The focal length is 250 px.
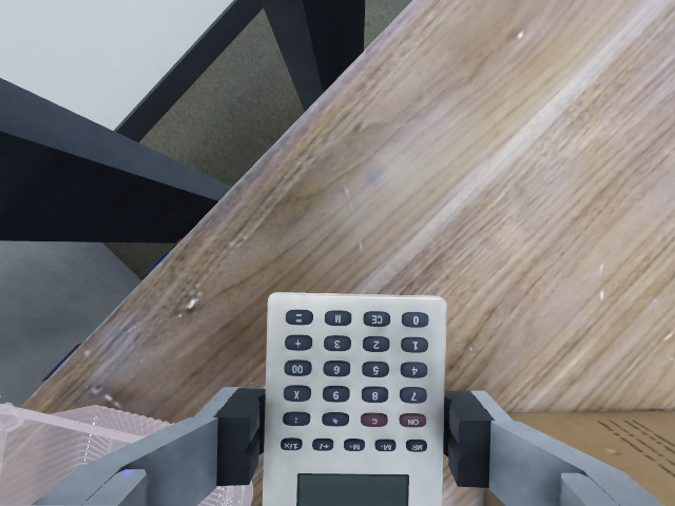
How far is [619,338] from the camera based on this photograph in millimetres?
153

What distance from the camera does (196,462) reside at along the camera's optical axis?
0.208 feet

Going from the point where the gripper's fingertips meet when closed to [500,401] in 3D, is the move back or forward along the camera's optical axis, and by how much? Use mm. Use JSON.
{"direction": "forward", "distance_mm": 77}

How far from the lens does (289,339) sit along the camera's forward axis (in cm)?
7.7

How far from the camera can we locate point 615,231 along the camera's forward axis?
151 millimetres

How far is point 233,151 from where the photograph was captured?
1.06m

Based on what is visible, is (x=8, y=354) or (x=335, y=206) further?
(x=8, y=354)

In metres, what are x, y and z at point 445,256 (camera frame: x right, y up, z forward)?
(0.073, -0.003, 0.162)

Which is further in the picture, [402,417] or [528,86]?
[528,86]

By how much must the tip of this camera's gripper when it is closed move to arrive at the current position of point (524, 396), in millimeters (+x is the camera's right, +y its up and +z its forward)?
(120, -45, 75)

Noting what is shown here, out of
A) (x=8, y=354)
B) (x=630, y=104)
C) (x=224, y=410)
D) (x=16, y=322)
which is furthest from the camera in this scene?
(x=16, y=322)

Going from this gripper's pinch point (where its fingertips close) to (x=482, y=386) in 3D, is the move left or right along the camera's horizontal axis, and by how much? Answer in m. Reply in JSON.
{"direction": "right", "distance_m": 0.092}

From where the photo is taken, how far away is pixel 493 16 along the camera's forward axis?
0.508 ft

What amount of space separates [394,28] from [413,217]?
122 mm

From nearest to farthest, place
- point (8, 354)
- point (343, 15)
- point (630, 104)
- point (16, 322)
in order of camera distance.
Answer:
point (630, 104)
point (343, 15)
point (8, 354)
point (16, 322)

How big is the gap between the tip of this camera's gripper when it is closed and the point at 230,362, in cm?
12.1

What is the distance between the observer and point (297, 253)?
0.17 metres

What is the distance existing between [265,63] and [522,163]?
1.19m

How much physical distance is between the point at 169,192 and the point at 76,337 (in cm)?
60.1

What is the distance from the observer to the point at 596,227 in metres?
0.15

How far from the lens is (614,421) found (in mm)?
143

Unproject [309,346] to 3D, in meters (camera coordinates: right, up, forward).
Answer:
(-0.008, -0.028, 0.076)

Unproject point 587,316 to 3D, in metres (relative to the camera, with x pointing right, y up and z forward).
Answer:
(0.168, -0.043, 0.154)

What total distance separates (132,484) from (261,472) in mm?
168

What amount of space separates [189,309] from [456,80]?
0.23 metres

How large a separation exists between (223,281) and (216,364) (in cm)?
5.5
